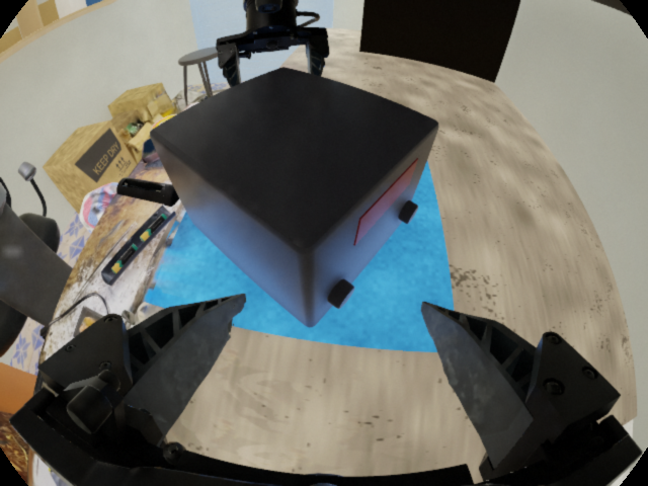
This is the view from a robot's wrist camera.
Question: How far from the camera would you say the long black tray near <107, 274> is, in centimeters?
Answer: 25 centimeters

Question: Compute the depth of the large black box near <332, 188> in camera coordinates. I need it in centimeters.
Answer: 14 centimeters

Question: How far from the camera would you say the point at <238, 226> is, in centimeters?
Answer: 16 centimeters

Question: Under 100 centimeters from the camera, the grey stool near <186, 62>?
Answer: No

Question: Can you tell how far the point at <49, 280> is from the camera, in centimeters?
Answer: 26 centimeters

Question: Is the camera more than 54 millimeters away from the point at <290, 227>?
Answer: Yes

